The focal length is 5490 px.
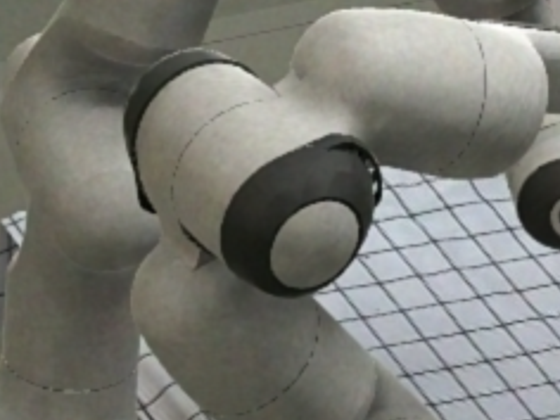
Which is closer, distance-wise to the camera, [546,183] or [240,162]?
[240,162]

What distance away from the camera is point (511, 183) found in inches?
172.97

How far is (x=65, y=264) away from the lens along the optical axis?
167.94 inches

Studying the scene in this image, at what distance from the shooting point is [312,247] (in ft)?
11.964

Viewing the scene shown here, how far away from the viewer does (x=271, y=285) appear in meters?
3.662

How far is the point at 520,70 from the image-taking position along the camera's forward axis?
3.765 metres

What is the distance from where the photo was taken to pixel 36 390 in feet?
14.350

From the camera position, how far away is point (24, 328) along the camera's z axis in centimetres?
435.4

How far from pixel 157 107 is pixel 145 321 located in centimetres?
14.6

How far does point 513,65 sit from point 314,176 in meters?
0.196

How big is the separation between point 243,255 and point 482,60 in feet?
0.754

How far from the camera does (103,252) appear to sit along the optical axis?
4218mm

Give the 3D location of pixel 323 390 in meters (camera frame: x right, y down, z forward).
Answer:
(0.030, 0.125, 3.797)

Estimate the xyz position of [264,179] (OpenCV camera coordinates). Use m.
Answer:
(-0.010, -0.020, 3.645)

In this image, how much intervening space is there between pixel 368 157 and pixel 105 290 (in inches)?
25.96

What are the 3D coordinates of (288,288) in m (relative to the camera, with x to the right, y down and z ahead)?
(0.006, 0.052, 3.667)

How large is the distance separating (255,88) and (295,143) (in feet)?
0.243

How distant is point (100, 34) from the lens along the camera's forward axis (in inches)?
166.03

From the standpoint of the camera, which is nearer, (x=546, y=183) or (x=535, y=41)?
(x=535, y=41)

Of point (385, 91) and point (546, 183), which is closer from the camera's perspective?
point (385, 91)

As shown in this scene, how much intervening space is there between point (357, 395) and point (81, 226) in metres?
0.450
